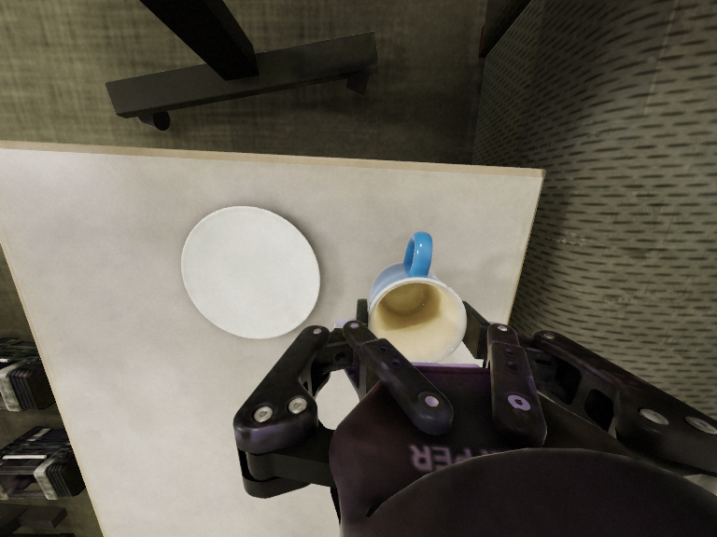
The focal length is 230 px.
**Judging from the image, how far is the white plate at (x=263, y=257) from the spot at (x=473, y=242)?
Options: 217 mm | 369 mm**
217 mm

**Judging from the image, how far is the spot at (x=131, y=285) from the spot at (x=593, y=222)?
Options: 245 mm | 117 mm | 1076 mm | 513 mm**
513 mm

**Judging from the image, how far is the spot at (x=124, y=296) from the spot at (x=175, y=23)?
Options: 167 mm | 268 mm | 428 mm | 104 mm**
428 mm

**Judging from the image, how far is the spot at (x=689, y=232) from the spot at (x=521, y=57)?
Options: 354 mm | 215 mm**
354 mm

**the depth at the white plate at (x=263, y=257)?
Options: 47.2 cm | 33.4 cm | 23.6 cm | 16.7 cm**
23.6 cm

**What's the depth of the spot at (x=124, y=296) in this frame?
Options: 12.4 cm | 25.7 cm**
25.7 cm

